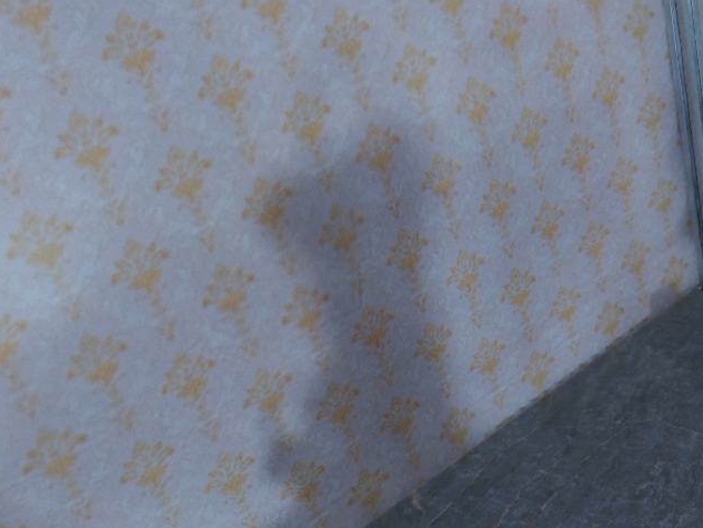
Need depth of the surface at (648, 129) from the camera. I need it in metres. -> 1.2
Range to the surface at (393, 221) in metres? -> 1.0
What's the distance to the surface at (599, 206) from the camera position in metres? -> 1.2
Which one is closer up, the surface at (668, 35) or the surface at (701, 466)? -> surface at (701, 466)
Compute the norm of the vector from the surface at (668, 35) to the surface at (701, 466). I need it in metres. -> 0.6
